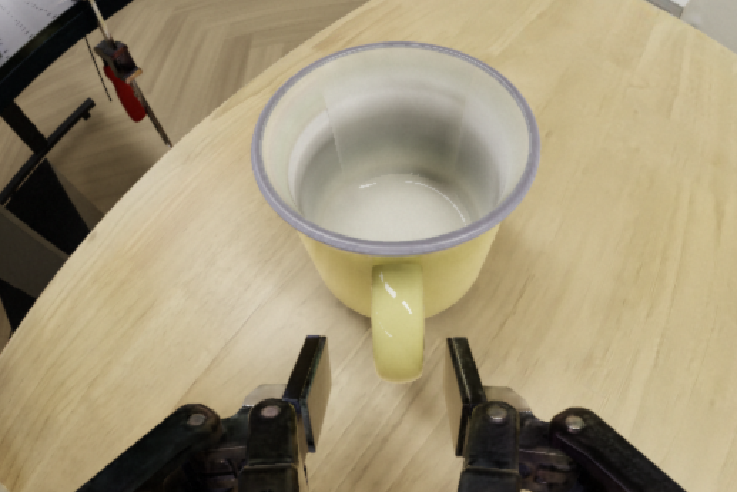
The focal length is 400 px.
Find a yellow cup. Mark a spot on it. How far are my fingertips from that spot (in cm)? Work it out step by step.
Where the fingertips would meet: pixel (387, 358), depth ~ 13.5 cm
Yellow cup: pixel (421, 124), depth ~ 17.7 cm
Forward = object depth - fingertip depth = 17.7 - 13.5 = 4.2 cm
Right of the fingertips ~ 1.5 cm
Down from the fingertips ~ -9.5 cm
Distance = sqrt(forward**2 + right**2 + down**2) = sqrt(4.2**2 + 1.5**2 + (-9.5)**2) = 10.5 cm
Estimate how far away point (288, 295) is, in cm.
18.9
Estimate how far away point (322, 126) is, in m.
0.159
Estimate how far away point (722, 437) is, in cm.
14.3
